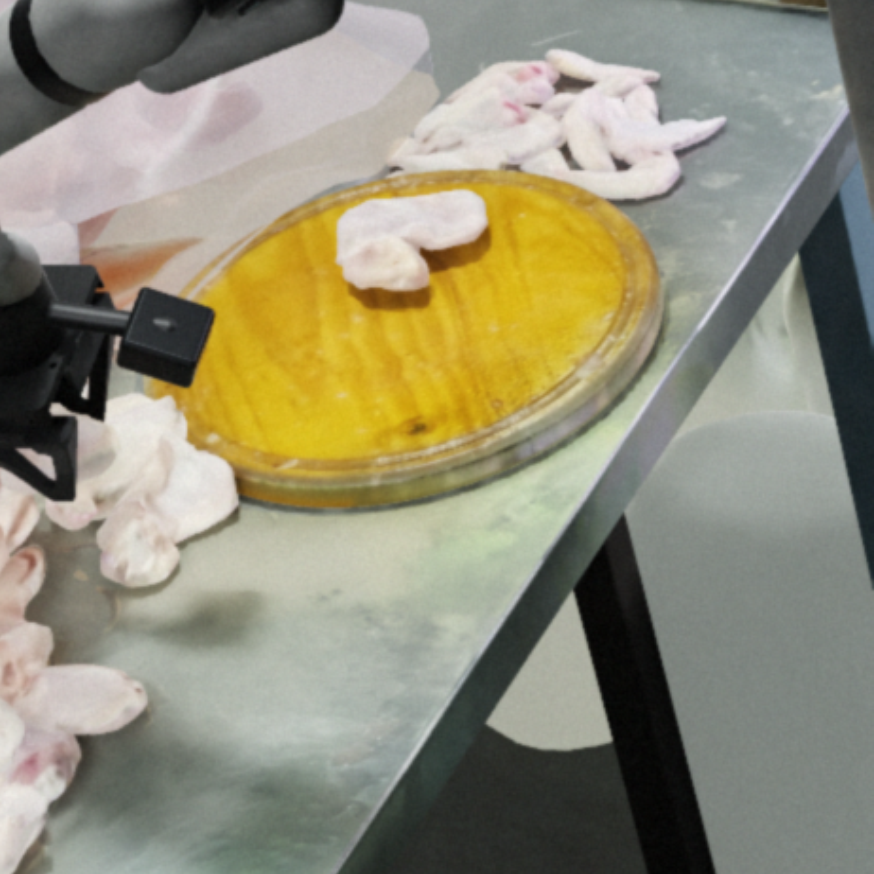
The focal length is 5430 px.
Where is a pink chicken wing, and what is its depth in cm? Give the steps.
Position in the image: (99, 702)
Edges: (18, 699), (147, 699)
Size in pixels = 147 - 18 = 129 px
Physical size ≈ 7.1 cm
Depth = focal length * physical size / size in pixels = 5430 * 7.1 / 129 = 298.9 cm
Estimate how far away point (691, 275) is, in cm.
306.9
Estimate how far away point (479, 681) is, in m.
2.84
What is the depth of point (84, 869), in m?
2.78
